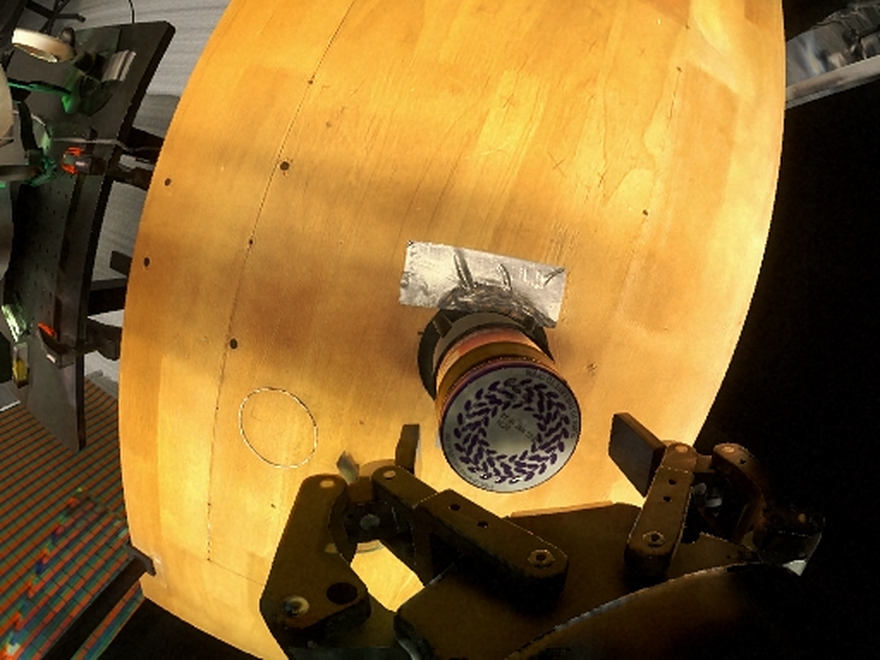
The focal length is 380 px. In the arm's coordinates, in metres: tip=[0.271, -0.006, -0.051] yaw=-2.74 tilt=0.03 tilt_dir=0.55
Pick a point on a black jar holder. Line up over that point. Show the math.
Black jar holder: at (449, 325)
Where the gripper would land: (512, 426)
Offset right in the image ≈ -0.029 m
Offset up in the image ≈ 0.032 m
Image right, in the arm's axes = (cos(yaw), sin(yaw)) = (cos(-2.74), sin(-2.74)) = (-0.920, -0.391)
Image up, in the arm's axes = (-sin(yaw), cos(yaw)) = (0.391, -0.920)
Move = offset right · image right + offset up · image up = -0.029 · (-0.920, -0.391) + 0.032 · (0.391, -0.920) = (0.039, -0.018) m
Goal = tip + move = (0.271, -0.006) + (0.039, -0.018) = (0.310, -0.024) m
Length of the move = √(0.039² + (-0.018)²) = 0.043 m
Lined up before the move (within 0.02 m)? 0.043 ≥ 0.02, so no
